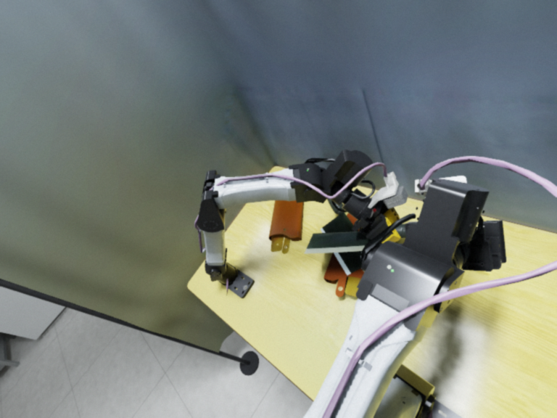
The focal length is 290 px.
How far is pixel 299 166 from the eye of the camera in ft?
2.120

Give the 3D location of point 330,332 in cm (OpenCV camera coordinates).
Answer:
(13.5, 32.1, 74.9)

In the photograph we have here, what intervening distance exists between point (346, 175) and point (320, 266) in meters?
0.355

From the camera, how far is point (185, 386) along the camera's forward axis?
167.0 centimetres

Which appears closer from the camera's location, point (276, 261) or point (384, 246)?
point (384, 246)

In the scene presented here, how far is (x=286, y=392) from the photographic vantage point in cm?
140.8

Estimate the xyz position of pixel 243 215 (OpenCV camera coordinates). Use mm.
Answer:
(-142, 25, 1154)

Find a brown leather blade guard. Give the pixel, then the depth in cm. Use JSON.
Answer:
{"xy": [281, 218], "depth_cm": 102.5}

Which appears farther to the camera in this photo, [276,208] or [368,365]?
[276,208]

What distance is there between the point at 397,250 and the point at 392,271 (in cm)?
2.5

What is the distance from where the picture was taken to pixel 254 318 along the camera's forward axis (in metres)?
0.871

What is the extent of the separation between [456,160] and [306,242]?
639 millimetres

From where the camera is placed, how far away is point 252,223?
110.2 cm

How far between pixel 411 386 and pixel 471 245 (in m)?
0.268

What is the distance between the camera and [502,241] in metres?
0.400

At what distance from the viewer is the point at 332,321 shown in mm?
761

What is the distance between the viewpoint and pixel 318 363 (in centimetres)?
72.0

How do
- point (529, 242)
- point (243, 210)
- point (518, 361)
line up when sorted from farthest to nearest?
point (243, 210), point (529, 242), point (518, 361)
